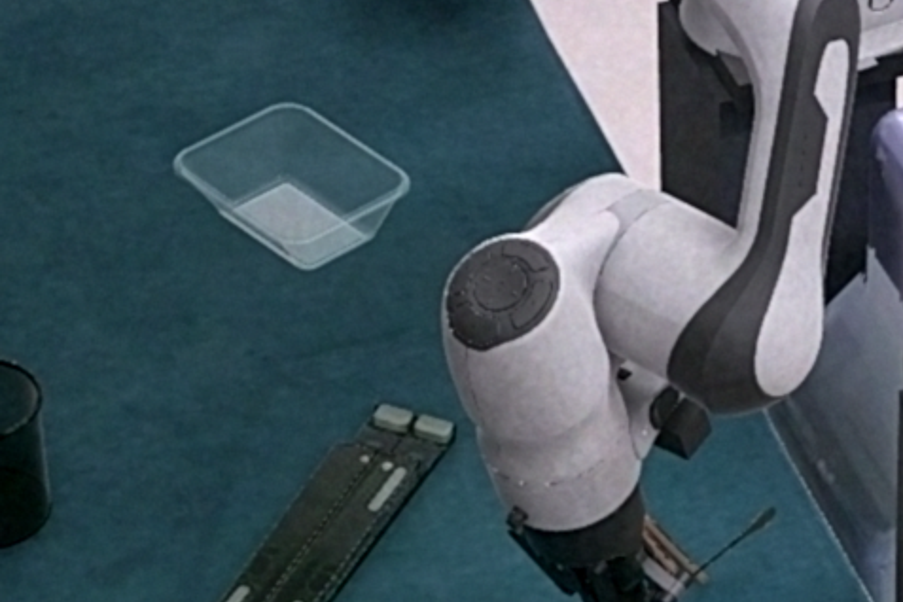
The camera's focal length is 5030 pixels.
Input: Does the clear plastic container at (x=292, y=146) have a width larger than 0.2 metres?
Output: nope
